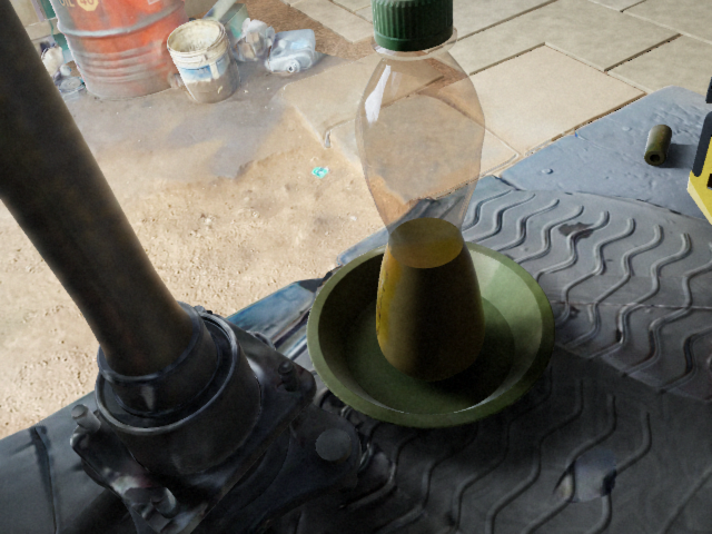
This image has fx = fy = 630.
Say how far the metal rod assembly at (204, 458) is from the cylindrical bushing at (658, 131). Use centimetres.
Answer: 40 cm.
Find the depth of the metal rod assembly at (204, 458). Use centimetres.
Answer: 25 cm.
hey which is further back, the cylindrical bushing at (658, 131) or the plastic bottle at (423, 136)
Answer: The cylindrical bushing.
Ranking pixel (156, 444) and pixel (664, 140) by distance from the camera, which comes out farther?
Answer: Pixel (664, 140).
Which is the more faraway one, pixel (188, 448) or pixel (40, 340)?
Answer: Pixel (40, 340).
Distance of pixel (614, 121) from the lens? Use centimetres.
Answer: 51 cm.
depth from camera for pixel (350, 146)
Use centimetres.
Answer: 225 cm.
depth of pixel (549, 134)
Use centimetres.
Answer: 216 cm.
